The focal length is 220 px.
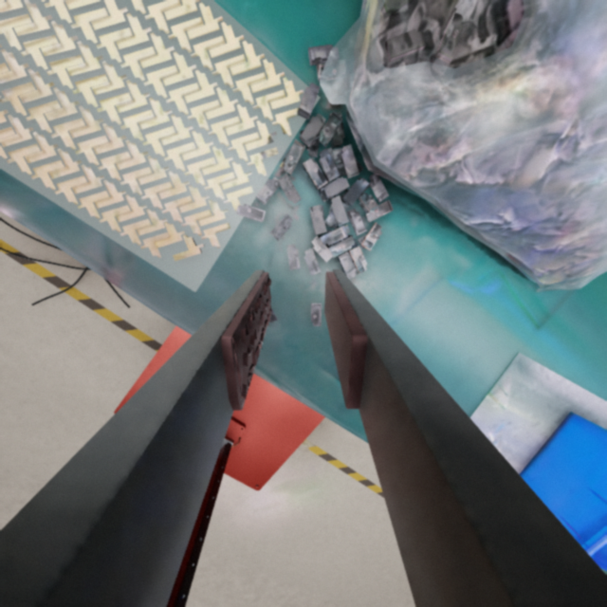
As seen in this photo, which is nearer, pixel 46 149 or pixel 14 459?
pixel 46 149

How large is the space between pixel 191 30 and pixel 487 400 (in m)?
0.399

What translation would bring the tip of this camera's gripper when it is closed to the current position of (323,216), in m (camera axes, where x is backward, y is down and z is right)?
(-0.084, -0.066, 0.019)

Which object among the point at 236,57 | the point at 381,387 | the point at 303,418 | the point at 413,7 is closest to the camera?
the point at 381,387

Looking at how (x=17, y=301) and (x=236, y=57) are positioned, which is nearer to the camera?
(x=236, y=57)

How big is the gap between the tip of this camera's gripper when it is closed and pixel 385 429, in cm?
6.9

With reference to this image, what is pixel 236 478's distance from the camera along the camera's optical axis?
31.37 inches

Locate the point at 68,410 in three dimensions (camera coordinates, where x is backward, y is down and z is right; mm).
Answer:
(-970, 461, -1014)

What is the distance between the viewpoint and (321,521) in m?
1.209

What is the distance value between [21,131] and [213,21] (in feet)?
0.503

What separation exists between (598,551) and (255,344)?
43.8 centimetres

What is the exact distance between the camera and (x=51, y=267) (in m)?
0.842

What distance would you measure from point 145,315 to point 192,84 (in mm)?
954

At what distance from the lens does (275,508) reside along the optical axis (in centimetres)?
116.8

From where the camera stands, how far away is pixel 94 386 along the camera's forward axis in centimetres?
95.5

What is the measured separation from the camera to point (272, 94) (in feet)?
0.532

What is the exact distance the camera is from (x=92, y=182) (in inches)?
6.55

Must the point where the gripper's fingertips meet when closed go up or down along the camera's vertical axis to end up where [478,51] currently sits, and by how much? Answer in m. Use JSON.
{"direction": "up", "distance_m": 0.139}

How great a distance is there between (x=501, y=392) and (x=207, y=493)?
0.679 m

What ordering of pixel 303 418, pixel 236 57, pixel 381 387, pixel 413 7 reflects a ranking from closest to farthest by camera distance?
pixel 381 387, pixel 413 7, pixel 236 57, pixel 303 418

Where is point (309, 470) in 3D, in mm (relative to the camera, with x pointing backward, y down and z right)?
(-1130, 842, 31)

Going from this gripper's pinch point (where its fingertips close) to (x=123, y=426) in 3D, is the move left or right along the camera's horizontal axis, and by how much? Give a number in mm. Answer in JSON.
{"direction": "left", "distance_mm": 18}

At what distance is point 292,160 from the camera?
17.0cm

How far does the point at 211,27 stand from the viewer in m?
0.151

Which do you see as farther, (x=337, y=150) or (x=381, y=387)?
(x=337, y=150)

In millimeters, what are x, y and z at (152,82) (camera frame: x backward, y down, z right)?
(-156, -153, -105)

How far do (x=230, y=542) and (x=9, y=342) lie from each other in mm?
1395
